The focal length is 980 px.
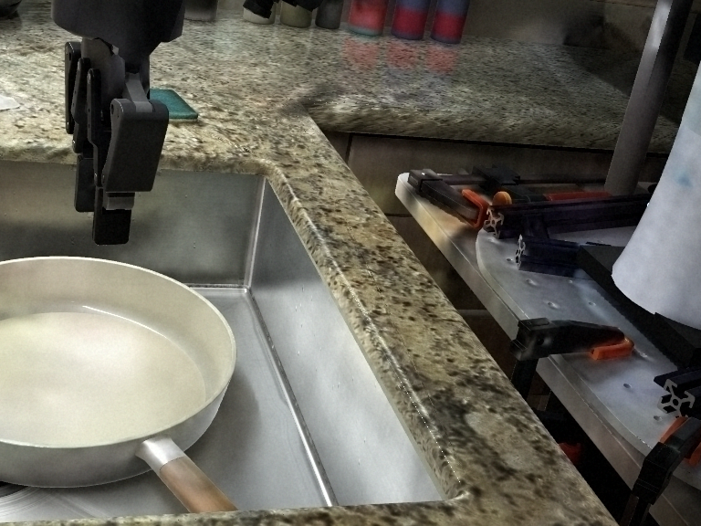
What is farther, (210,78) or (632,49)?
(632,49)

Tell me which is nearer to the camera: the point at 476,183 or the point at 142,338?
the point at 142,338

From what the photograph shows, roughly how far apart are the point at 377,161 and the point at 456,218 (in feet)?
1.04

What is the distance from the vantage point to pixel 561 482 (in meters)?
0.60

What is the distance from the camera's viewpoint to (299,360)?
0.88 meters

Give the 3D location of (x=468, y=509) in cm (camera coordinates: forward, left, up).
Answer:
(56.1, -6.7, -14.0)

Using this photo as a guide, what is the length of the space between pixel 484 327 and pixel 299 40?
51.6cm

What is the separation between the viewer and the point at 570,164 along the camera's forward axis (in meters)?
1.40

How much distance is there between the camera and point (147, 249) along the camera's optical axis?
101.5 cm

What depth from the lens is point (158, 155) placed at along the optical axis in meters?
0.55

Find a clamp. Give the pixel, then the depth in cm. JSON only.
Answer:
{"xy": [508, 185], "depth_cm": 106.2}

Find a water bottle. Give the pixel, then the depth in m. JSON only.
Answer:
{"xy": [412, 26], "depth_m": 1.616}

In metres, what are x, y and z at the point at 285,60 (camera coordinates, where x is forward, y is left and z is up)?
(1.371, 0.091, 0.283)

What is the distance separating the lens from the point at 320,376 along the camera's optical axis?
82.2cm

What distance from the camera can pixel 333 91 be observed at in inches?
50.17

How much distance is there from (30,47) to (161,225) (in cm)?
37.0

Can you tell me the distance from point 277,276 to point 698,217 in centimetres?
39.7

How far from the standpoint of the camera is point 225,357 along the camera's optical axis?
0.87 m

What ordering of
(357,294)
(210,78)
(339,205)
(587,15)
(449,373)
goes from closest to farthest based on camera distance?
(449,373) → (357,294) → (339,205) → (210,78) → (587,15)
